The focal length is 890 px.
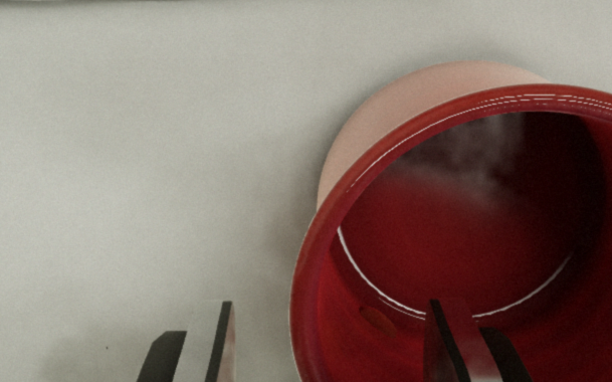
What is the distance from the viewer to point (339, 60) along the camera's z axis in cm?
23.7

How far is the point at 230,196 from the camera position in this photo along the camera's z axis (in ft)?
0.81

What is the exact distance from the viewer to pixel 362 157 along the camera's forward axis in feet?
0.53

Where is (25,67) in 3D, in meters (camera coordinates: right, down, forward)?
(-0.075, -0.033, 0.238)

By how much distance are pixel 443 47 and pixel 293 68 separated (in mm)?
40

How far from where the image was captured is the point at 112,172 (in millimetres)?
246

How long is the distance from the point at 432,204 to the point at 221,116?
6.3 centimetres

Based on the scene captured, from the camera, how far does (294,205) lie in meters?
0.25

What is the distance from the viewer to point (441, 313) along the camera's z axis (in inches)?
6.24

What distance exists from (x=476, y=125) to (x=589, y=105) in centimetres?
8.1

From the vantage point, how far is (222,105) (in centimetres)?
24.1

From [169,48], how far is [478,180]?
0.299 feet

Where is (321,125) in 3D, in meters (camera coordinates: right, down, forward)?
(0.004, -0.018, 0.242)

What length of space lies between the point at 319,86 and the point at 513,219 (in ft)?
0.21

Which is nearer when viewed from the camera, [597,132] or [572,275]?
[597,132]

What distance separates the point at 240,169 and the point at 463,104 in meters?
0.10

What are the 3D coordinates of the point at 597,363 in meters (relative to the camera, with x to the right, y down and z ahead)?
(0.070, 0.042, 0.213)

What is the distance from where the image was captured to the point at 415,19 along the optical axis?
0.767ft

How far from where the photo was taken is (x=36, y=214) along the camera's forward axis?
250mm

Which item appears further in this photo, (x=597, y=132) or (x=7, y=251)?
(x=7, y=251)
